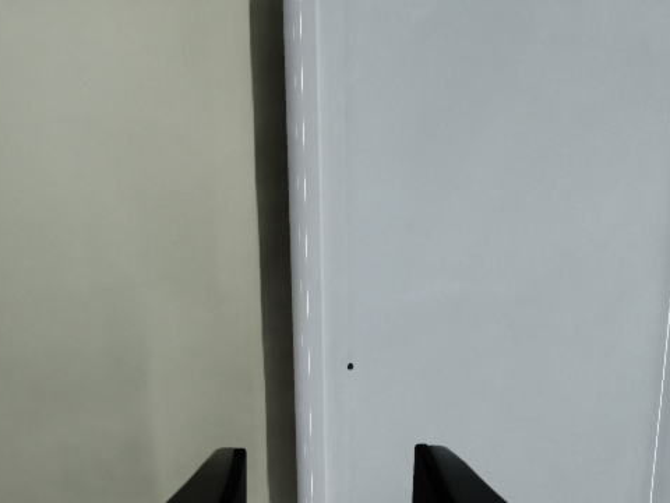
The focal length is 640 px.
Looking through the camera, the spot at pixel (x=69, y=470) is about 130 mm away.
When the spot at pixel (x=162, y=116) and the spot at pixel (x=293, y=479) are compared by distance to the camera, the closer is the spot at pixel (x=162, y=116).
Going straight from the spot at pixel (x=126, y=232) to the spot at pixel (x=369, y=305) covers 68 mm.
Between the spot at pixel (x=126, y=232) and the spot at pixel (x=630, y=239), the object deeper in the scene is the spot at pixel (x=630, y=239).
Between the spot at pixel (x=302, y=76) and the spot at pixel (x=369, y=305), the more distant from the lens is the spot at pixel (x=369, y=305).
